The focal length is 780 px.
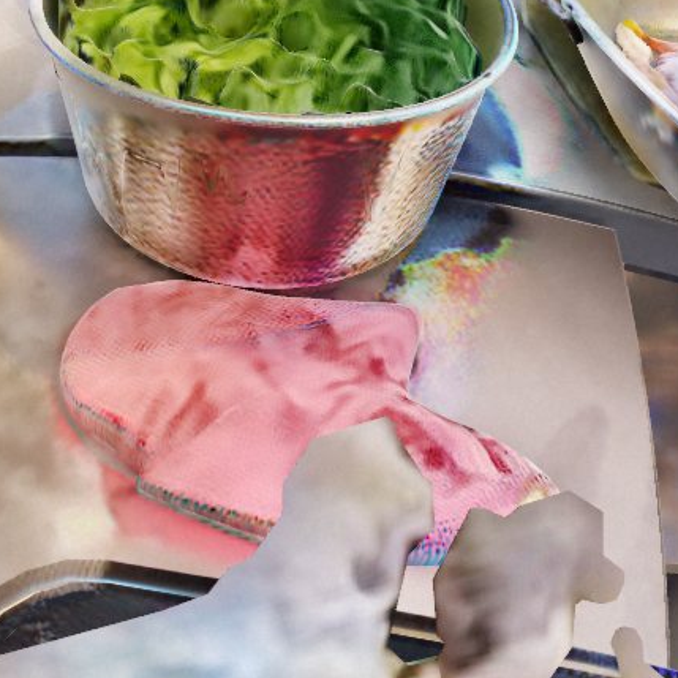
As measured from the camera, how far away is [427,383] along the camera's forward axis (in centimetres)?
29.5

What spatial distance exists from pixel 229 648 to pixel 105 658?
19 millimetres

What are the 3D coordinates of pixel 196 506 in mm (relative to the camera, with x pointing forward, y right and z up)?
(247, -46, -54)

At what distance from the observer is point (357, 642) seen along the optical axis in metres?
0.109

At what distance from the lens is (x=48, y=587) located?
14.0 centimetres

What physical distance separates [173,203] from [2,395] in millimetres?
94

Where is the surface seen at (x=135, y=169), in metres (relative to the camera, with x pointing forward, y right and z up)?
(0.257, -0.067, 0.060)

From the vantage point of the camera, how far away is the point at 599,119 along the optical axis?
403 mm

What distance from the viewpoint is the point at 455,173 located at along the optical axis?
1.192 feet

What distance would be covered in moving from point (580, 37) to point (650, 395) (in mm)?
779

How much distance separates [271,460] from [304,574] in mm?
138

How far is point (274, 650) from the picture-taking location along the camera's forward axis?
10.7cm

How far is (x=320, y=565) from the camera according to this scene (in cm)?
10.7

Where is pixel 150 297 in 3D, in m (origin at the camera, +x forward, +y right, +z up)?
(0.273, -0.066, 0.016)

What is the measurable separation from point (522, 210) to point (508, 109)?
2.94 inches

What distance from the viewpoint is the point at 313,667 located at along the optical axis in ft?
0.349

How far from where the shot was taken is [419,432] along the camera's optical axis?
252 mm
